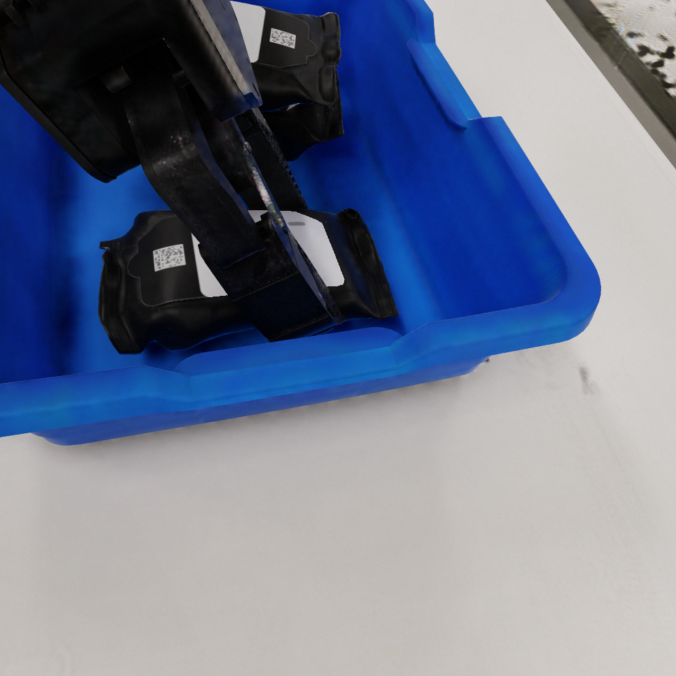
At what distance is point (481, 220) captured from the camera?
258 mm

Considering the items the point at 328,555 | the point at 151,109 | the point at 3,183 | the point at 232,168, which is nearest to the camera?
the point at 151,109

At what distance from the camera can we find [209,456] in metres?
0.235

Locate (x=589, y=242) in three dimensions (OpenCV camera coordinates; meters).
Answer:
(0.150, -0.057, 0.334)

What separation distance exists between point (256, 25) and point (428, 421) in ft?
0.745

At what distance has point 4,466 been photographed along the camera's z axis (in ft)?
0.733

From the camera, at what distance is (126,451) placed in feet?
0.762

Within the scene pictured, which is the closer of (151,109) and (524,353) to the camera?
(151,109)

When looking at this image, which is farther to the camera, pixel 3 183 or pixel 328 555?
pixel 3 183

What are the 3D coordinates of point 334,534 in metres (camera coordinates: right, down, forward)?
(-0.002, 0.078, 0.224)

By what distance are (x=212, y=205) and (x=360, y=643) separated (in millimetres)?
160

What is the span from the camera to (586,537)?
0.234m

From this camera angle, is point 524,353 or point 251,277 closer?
point 251,277

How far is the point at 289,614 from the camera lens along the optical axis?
206mm

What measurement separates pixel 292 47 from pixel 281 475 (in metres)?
0.222

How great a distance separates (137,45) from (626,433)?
9.95 inches

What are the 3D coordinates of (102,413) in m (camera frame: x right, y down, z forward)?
(-0.067, 0.021, 0.160)

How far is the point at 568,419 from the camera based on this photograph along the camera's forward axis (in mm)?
265

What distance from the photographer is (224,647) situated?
198 millimetres

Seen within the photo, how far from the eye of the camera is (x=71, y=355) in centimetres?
25.1

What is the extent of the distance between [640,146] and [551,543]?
300mm

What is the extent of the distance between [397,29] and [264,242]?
21.0cm

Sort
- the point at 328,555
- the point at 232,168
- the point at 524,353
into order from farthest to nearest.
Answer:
the point at 524,353
the point at 328,555
the point at 232,168
